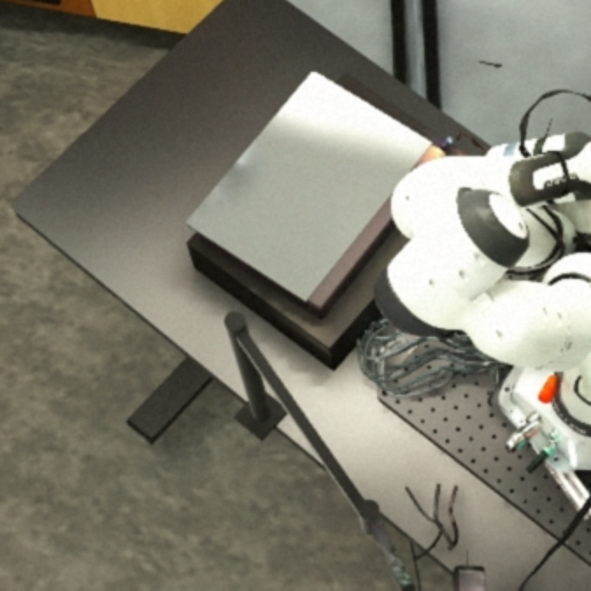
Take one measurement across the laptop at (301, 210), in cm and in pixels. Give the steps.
Actual span: about 34.8 cm
Opposite edges: (251, 275), (380, 110)
Span in the image = sqrt((380 - 251)^2 + (275 - 110)^2) = 209 px
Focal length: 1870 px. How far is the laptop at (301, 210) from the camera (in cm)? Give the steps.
Distance from the camera = focal length * actual span / span in the image = 1870 * 34.8 / 209 = 311.4 cm
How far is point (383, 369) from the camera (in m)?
2.94
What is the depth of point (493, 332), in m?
2.31
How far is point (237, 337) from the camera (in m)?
2.63
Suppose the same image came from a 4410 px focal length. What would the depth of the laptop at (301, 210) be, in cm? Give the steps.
Distance from the camera = focal length * actual span / span in the image = 4410 * 34.8 / 209 = 734.3 cm
